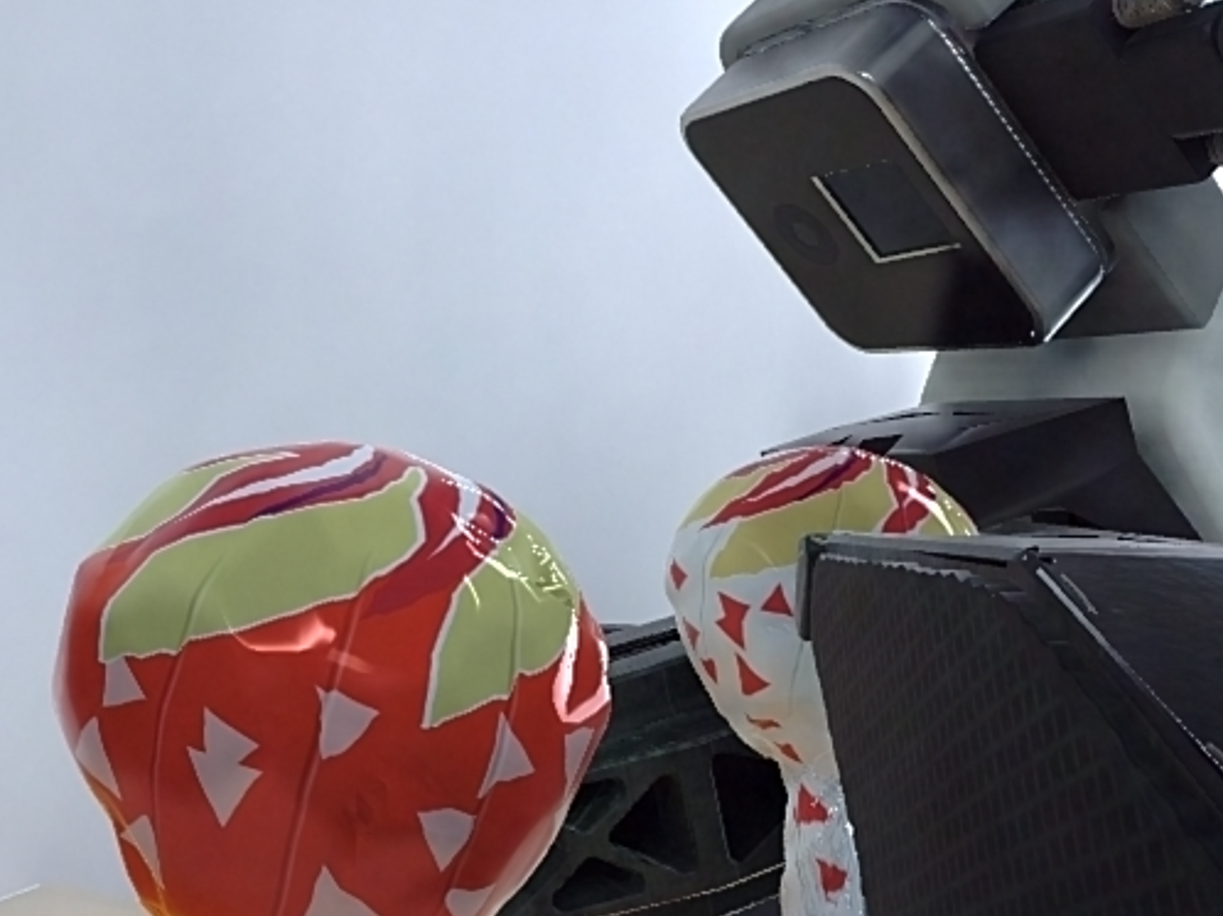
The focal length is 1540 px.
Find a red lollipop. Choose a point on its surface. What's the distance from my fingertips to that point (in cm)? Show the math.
Where the fingertips would meet: at (393, 586), depth ≈ 8.3 cm
Red lollipop: at (268, 627), depth ≈ 6.6 cm
Forward = object depth - fingertip depth = 6.6 - 8.3 = -1.7 cm
Right of the fingertips ≈ -0.4 cm
Down from the fingertips ≈ 0.0 cm
Distance = √(forward² + right² + down²) = √((-1.7)² + (-0.4)² + 0.0²) = 1.7 cm
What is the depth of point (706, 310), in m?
1.819
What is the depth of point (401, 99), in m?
1.224
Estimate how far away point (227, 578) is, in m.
0.067
